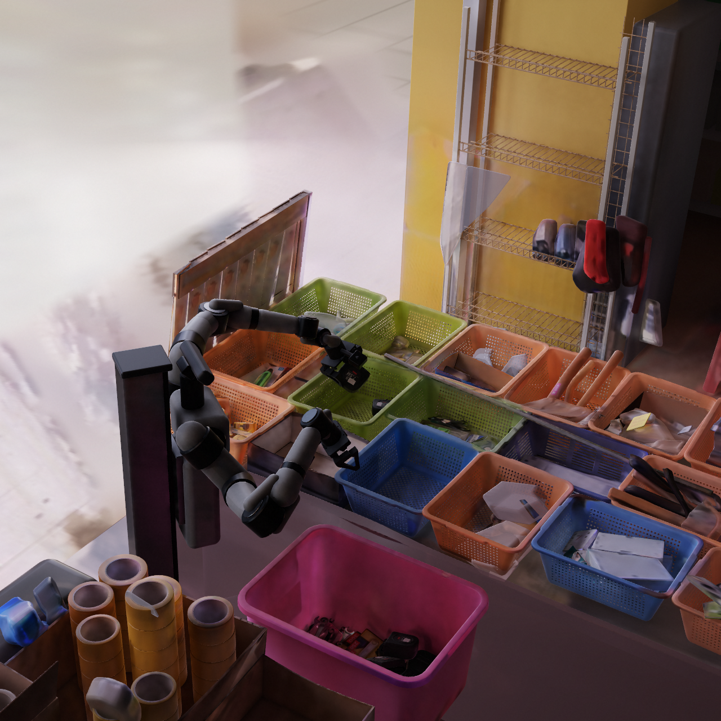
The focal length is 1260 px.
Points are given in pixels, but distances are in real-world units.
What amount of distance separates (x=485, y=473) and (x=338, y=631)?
592 millimetres

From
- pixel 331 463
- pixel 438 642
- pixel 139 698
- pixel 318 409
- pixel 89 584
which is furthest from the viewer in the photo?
pixel 331 463

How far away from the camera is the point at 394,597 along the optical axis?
3341mm

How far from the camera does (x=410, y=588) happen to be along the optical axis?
3.298m

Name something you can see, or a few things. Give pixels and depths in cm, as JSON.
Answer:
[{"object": "blue mesh basket", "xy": [399, 428], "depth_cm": 362.9}, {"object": "green basket", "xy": [399, 312], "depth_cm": 426.9}, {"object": "long rod", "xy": [428, 375], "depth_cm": 384.0}, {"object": "blue bin", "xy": [681, 567], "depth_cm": 324.2}, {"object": "orange basket", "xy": [488, 468], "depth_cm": 351.8}]

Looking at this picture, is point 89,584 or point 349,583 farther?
point 349,583

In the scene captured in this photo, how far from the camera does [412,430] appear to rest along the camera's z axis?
11.890 ft

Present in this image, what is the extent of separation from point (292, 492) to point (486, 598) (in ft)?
1.932

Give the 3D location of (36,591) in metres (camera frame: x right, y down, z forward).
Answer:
(-0.720, 0.513, 2.808)

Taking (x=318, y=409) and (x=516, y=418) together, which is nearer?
(x=318, y=409)

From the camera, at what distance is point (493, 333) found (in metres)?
4.113

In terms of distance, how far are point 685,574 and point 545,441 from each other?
2.392 ft

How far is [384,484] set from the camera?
357.1 centimetres

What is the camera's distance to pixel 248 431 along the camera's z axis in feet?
12.232

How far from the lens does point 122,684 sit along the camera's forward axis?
7.934ft

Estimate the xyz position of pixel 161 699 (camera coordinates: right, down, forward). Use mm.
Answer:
(-392, 668, 2488)

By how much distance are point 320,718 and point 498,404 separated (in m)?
1.250

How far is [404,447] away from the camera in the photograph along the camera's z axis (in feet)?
11.966
